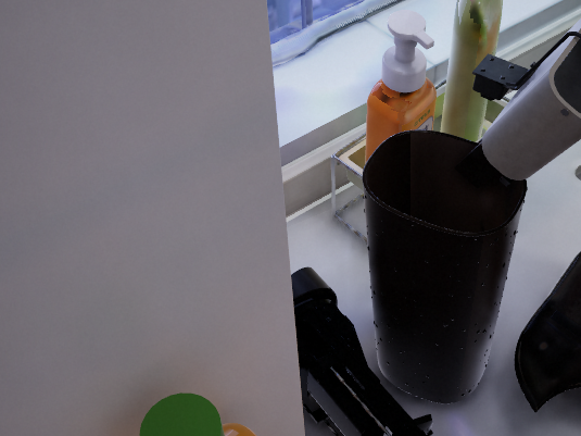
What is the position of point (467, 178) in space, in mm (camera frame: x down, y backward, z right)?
(-33, -677, 151)

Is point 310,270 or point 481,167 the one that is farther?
point 310,270

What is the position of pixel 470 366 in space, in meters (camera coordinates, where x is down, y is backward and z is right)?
(0.136, -0.730, 0.165)

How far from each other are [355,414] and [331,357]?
0.05m

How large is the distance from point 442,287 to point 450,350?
0.09m

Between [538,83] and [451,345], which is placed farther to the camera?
[451,345]

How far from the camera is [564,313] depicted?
2.466ft

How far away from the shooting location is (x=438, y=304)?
2.148 feet

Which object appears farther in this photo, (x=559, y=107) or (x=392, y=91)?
(x=392, y=91)

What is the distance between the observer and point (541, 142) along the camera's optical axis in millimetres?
522

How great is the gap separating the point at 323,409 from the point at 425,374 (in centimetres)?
10.0

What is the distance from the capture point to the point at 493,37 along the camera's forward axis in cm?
78.5

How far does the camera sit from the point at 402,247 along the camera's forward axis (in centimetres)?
62.3

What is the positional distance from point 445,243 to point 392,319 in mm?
131

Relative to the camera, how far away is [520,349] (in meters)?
0.74

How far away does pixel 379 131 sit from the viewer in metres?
0.81

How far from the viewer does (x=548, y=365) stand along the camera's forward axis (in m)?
0.73
